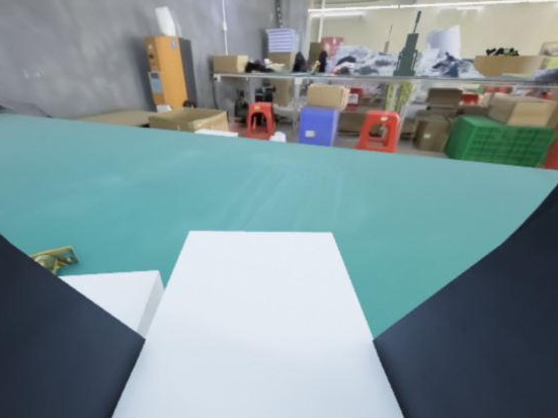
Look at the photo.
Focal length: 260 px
Q: How far away does point (282, 341) sit from the point where this was shot? Reply in plain English.
A: Its depth is about 7.7cm.
Q: How far away does point (363, 342) sit from the point where this was shot? Reply in plain English.
A: Its depth is about 7.9cm.
Q: How far away does point (328, 293) sit from the point where this was shot? Reply in plain English.
A: Its depth is about 9.4cm.
Q: How far away does point (209, 281) sit from the point where this was shot? Reply in plain English.
A: Its depth is about 9.5cm.
Q: How far away does point (236, 321) sit from the point where this was shot? Reply in plain English.
A: Its depth is about 8.1cm.
Q: How far away does point (232, 325) sit from the point where this was shot? Reply in plain English.
A: Its depth is about 8.0cm.
Q: For the log: distance between point (363, 342) and point (232, 325)? Reply in plain English.
A: Just about 4.0cm.
Q: What's the distance from my viewpoint to point (130, 391)? Reply in plain English.
A: The camera is 6.2cm from point (130, 391).
